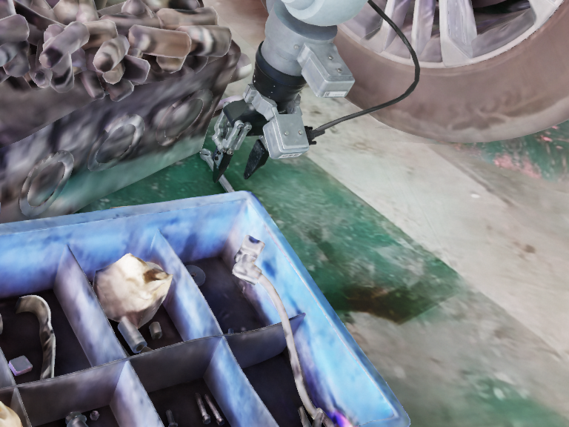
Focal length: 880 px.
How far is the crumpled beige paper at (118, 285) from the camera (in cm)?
92.8
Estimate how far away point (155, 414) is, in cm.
75.8
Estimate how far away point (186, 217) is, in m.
0.935
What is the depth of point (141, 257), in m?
0.947
